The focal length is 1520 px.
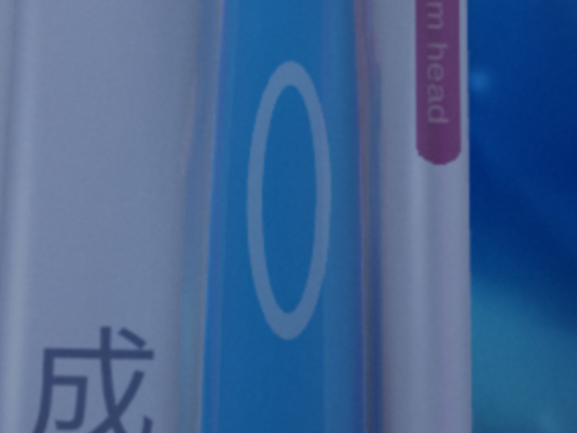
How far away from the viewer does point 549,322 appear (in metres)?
0.43

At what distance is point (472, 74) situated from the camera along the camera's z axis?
1.318 ft

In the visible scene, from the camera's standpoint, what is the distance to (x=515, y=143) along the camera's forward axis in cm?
40.6

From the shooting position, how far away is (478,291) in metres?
0.42

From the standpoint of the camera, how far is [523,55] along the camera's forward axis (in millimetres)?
399

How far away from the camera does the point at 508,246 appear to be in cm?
41.6

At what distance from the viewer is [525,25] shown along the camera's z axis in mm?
396
